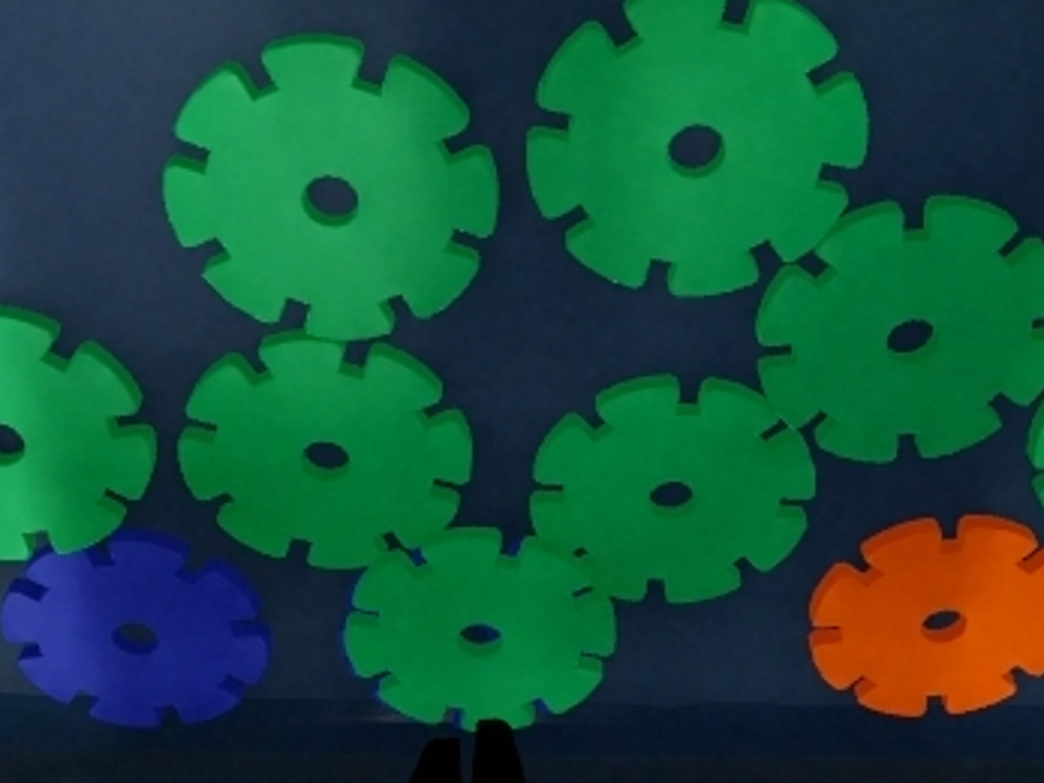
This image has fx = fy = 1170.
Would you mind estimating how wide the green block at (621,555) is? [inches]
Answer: 1.1 in.
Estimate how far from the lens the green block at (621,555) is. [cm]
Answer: 13.8 cm.
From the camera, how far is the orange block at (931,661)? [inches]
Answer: 5.8 in.
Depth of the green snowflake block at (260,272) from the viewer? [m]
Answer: 0.119 m.
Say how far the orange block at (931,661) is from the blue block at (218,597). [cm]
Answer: 8.9 cm.
